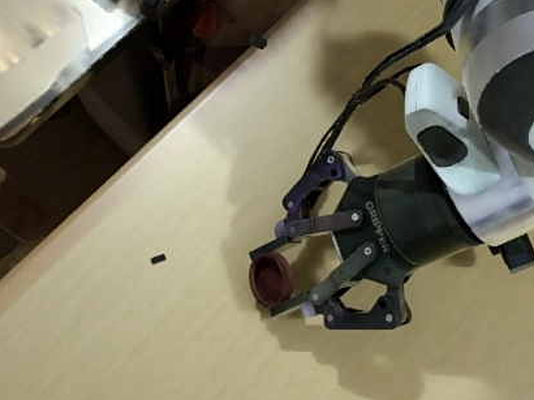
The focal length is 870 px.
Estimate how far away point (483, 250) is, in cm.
72.4
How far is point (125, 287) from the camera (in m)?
0.686
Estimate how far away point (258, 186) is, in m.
0.721
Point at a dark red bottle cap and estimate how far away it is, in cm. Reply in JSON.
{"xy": [262, 280], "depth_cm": 67.6}
